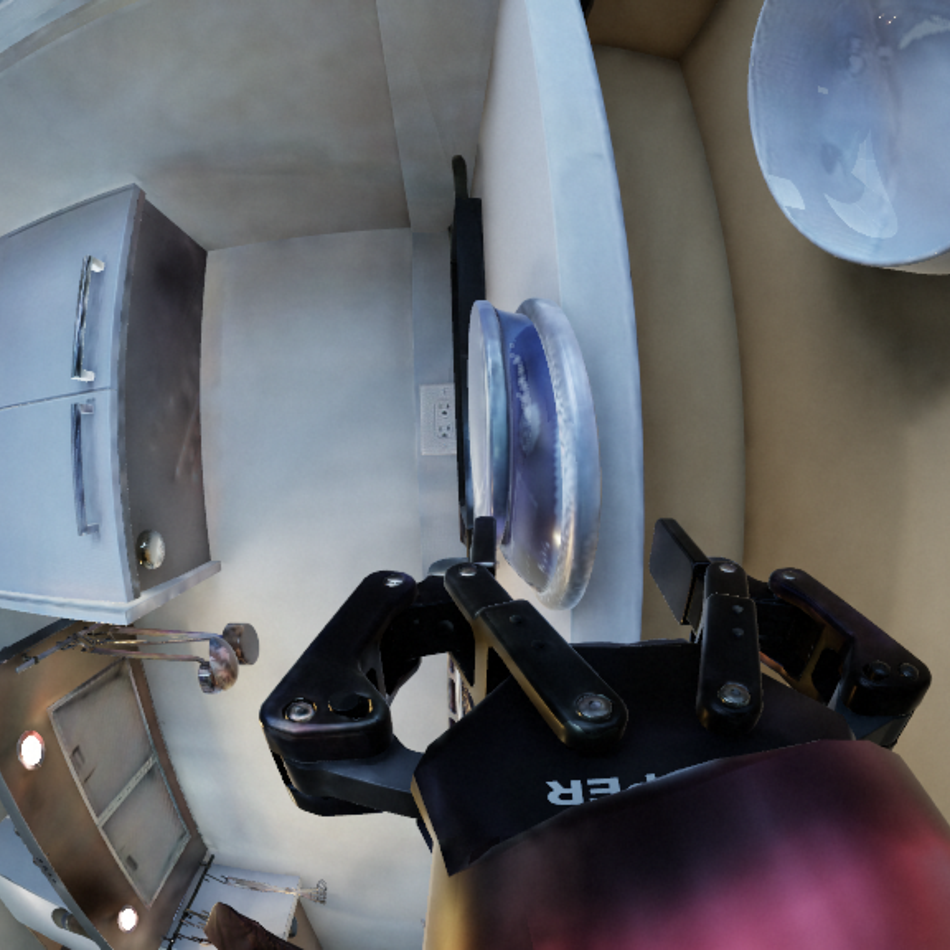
What vertical jog, in the gripper's frame, puts the fingertips in line with the point at <681, 299>?
A: up by 10.3 centimeters
B: down by 10.3 centimeters
Answer: A: up by 10.3 centimeters
Up or down in my own frame, to aim at the point at <790, 157>?
A: down
B: up
Answer: B: up
Where's the point at <673, 103> relative to the claw, left or right?
A: left
B: right
Answer: B: right
